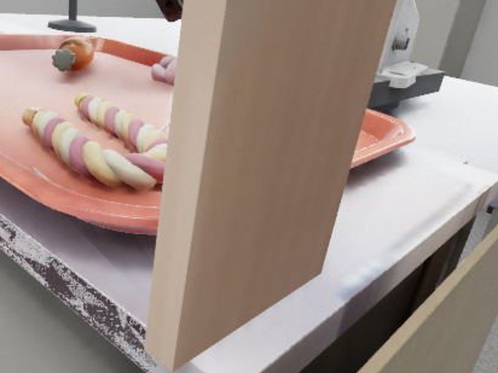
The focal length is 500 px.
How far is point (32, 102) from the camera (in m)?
0.36
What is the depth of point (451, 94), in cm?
67.6
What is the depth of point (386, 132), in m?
0.37
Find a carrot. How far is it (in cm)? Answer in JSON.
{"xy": [71, 48], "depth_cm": 44.1}
